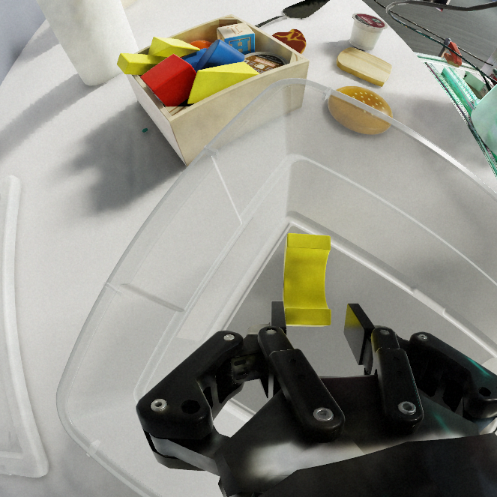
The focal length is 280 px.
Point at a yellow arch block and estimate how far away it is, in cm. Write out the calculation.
Position in the image: (306, 260)
Edges: (306, 233), (306, 326)
Apparent span = 326 − 233 = 93 px
Real span ≈ 6.2 cm
Distance = focal length × real span / apparent span = 280 × 6.2 / 93 = 18.7 cm
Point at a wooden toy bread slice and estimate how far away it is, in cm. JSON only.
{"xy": [360, 68], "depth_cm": 25.3}
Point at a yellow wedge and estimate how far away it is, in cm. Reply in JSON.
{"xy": [232, 73], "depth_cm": 16.1}
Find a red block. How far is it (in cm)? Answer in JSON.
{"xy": [159, 79], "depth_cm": 15.0}
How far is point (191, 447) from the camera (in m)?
0.070
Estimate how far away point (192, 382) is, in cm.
8.5
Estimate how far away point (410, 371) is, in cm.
8.7
